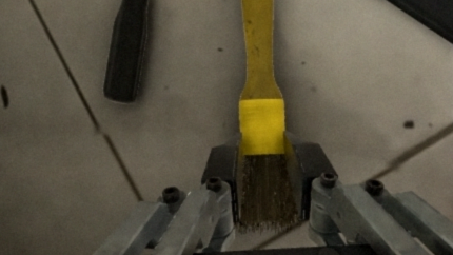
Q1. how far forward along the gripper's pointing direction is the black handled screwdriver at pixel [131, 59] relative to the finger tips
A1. Looks like 3.0 centimetres.

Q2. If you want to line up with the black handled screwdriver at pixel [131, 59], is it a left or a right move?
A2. Left, I think.

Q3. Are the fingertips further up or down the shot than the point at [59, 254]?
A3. The fingertips are further up in the shot.

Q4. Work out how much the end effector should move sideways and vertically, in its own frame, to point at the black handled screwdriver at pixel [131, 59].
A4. The gripper should go 8.2 centimetres left and 4.0 centimetres up.

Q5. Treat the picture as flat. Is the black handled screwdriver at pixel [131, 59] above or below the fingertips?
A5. The black handled screwdriver at pixel [131, 59] appears above the fingertips in the picture.

